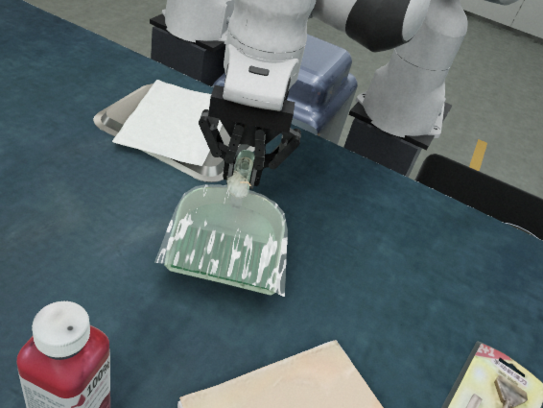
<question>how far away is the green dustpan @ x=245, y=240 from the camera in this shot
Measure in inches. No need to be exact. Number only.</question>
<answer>26</answer>
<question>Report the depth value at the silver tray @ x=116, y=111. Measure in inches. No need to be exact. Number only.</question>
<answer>36</answer>
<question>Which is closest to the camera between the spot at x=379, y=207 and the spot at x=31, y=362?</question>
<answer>spot at x=31, y=362</answer>
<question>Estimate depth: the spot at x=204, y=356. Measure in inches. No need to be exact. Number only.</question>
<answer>24</answer>
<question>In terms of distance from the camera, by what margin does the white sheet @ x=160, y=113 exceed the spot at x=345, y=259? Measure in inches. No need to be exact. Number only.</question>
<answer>6</answer>
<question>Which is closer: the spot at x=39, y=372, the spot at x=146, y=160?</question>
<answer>spot at x=39, y=372</answer>
